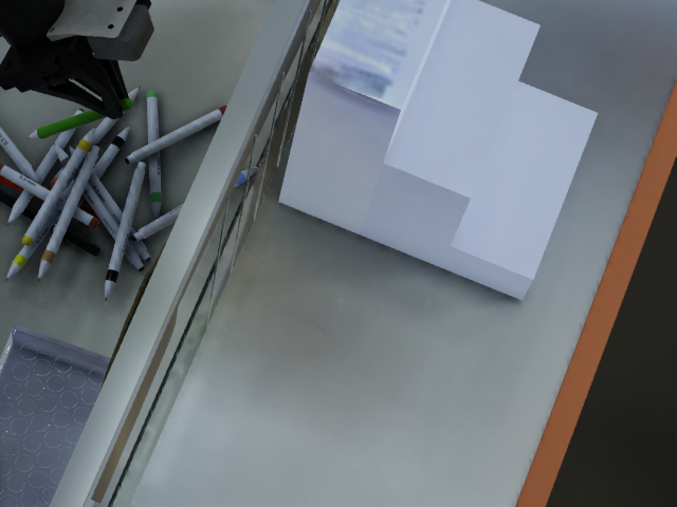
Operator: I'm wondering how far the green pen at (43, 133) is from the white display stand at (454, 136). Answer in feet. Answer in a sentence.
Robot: A straight line from the white display stand at (454, 136) to the green pen at (43, 133) would be 1.1 feet long.
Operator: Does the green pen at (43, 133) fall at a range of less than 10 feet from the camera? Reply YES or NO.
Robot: YES.
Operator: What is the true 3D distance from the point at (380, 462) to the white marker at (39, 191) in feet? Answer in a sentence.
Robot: In the real scene, the point at (380, 462) and the white marker at (39, 191) are separated by 1.3 feet, point to point.
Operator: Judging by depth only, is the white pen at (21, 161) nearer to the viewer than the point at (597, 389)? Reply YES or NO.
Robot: YES.
